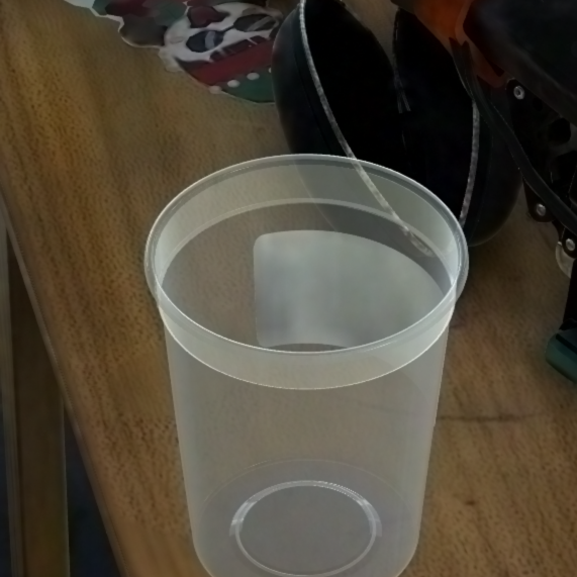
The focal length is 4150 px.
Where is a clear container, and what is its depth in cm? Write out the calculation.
Position in the image: (316, 419)
Endpoints: (171, 379), (441, 379)
Size in pixels = 441 - 171 = 270 px
True size ≈ 9.7 cm
Distance from the camera = focal length × true size / size in pixels = 4150 × 9.7 / 270 = 149.1 cm
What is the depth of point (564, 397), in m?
1.64
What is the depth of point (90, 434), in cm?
161.2
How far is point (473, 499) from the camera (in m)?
1.59
